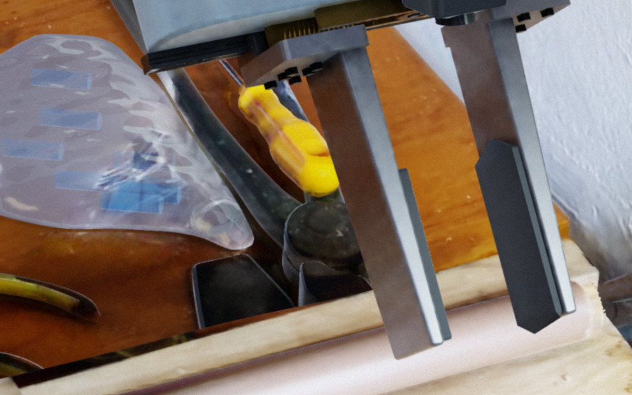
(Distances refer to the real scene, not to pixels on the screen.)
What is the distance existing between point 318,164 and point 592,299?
0.203m

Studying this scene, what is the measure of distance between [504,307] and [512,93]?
13.3cm

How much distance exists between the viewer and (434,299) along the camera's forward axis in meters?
0.942

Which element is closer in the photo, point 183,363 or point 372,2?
point 372,2

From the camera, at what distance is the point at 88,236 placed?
127.5cm

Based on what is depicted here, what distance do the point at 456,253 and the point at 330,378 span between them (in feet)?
0.762

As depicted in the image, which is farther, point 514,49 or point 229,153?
point 229,153

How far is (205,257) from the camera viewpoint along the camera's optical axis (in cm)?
126.7

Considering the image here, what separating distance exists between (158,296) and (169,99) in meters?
0.121

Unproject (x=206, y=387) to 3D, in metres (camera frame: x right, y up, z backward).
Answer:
(-0.035, -0.060, -1.033)

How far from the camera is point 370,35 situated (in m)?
1.376

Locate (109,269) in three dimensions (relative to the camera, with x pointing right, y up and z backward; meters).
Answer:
(-0.080, -0.028, -1.261)

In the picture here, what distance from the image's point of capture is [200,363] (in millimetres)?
1052

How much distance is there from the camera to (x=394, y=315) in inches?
37.67

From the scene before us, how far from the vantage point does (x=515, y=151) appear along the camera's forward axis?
0.960m

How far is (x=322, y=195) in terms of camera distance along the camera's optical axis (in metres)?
1.267

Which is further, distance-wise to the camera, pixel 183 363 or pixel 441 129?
pixel 441 129
